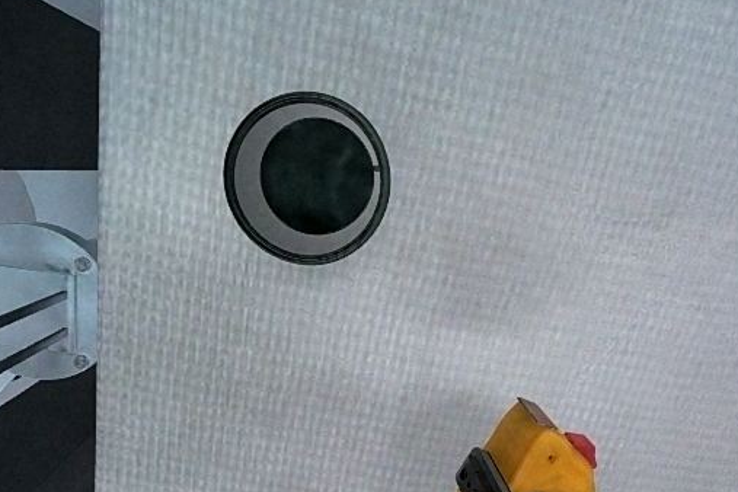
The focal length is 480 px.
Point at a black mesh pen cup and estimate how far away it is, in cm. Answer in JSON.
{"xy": [291, 150], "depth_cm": 33.6}
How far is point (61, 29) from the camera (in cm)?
43.5
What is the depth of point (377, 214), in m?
0.259
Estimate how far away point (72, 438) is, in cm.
65.0
